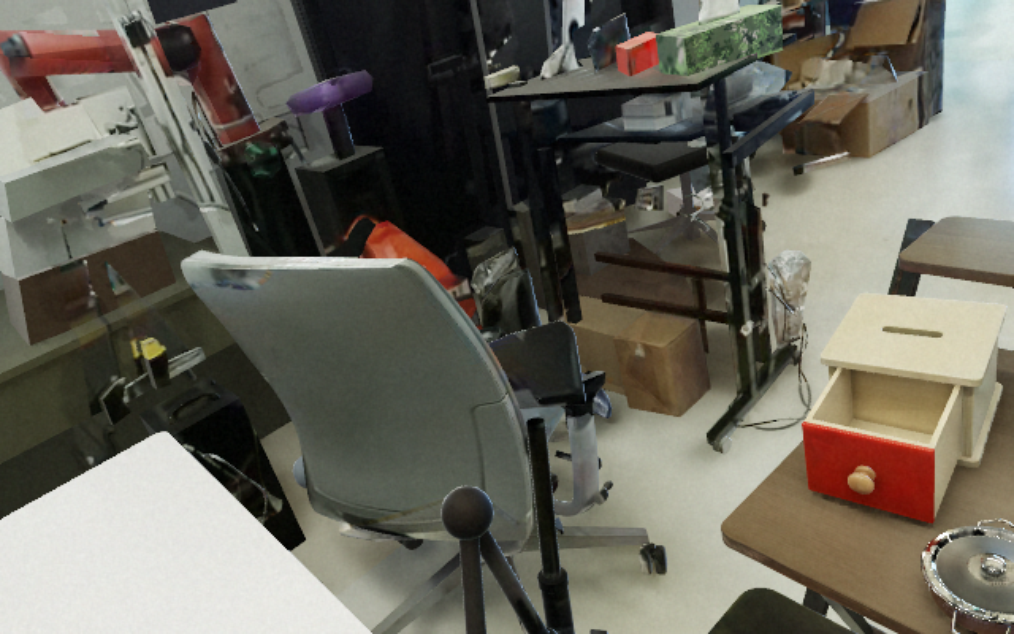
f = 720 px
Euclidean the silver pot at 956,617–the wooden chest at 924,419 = 0.239 m
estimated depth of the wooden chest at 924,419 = 0.764 m
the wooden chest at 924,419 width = 0.193 m
